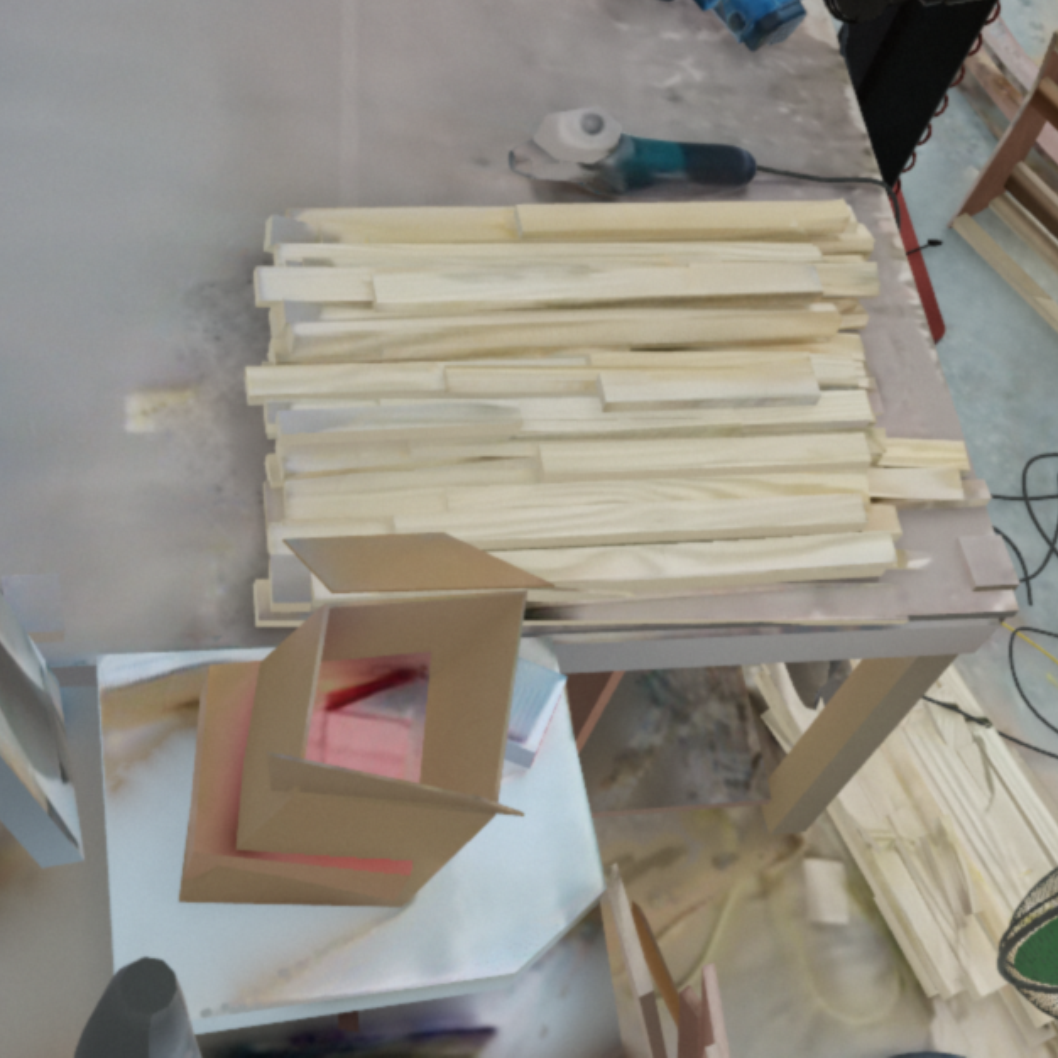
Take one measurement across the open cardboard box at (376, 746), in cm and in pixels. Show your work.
True span ≈ 30.3 cm
Edges: (196, 744), (505, 749)
Span in the image = √((505 − 196)² + (749 − 744)²) = 309 px
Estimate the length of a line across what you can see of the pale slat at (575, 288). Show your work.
True span ≈ 56.4 cm
Edges: (372, 293), (821, 284)
Span in the image = √((821 − 372)² + (293 − 284)²) = 449 px
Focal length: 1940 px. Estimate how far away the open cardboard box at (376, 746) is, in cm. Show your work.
Depth = focal length × true span ÷ span in the image = 1940 × 30.3 ÷ 309 = 190.2 cm
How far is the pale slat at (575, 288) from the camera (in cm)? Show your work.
Depth = focal length × true span ÷ span in the image = 1940 × 56.4 ÷ 449 = 243.7 cm
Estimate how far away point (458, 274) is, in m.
2.290
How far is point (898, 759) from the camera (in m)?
3.036
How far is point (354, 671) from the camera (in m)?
1.990
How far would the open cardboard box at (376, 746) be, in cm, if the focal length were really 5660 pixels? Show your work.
Depth = focal length × true span ÷ span in the image = 5660 × 30.3 ÷ 309 = 555.0 cm
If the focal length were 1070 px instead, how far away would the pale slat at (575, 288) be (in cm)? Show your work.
Depth = focal length × true span ÷ span in the image = 1070 × 56.4 ÷ 449 = 134.4 cm
